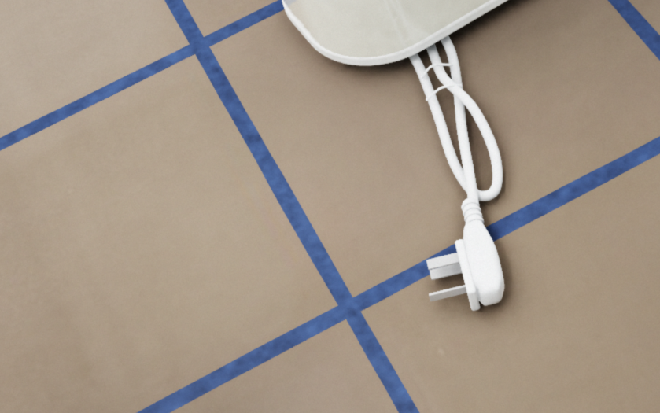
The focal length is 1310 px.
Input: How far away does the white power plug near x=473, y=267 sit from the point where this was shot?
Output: About 0.71 m
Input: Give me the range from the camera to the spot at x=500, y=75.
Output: About 0.80 m
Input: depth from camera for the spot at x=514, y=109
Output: About 0.79 m
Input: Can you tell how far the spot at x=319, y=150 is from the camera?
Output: About 0.80 m
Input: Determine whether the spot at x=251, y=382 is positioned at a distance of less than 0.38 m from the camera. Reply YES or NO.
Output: NO
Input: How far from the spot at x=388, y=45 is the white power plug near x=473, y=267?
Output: About 0.17 m
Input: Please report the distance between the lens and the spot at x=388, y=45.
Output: About 0.80 m
